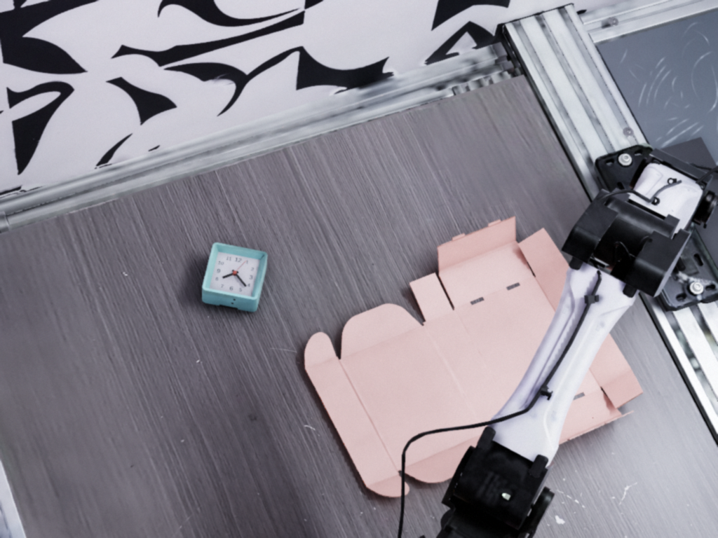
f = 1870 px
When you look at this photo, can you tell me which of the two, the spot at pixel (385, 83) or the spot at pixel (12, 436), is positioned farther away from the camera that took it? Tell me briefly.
I think the spot at pixel (385, 83).
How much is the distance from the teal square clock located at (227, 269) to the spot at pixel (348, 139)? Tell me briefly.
My estimate is 23 cm.
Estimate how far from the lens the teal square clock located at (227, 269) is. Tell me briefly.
Maybe 200 cm.
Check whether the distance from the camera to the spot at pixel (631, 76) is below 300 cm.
yes
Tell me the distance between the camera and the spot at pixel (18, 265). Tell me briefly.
201 cm.
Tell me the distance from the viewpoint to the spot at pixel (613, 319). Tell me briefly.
164 cm.
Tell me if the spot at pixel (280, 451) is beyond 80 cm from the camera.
yes
